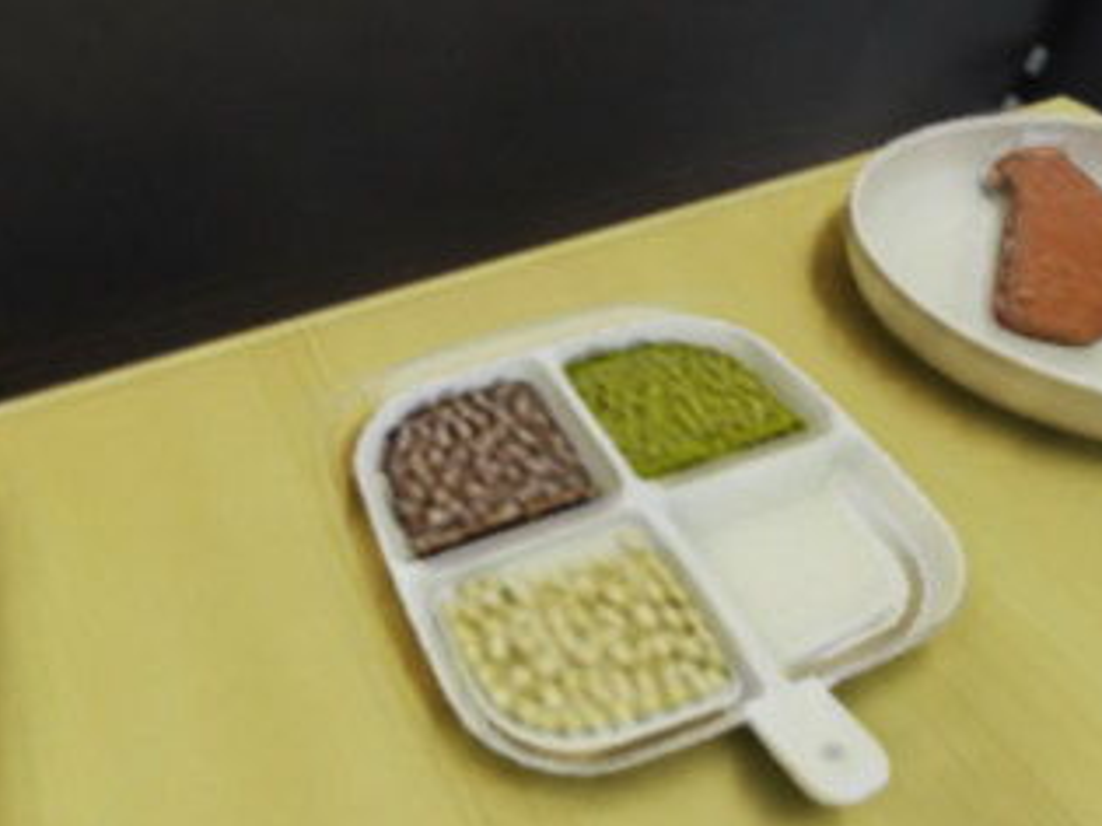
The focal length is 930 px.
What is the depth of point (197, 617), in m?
0.278
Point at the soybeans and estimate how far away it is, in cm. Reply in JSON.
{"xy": [530, 635], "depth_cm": 25.0}
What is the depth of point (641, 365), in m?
0.337
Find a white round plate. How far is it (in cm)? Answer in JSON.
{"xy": [921, 176], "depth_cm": 42.6}
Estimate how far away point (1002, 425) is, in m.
0.327
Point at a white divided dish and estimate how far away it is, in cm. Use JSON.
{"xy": [788, 551], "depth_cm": 28.6}
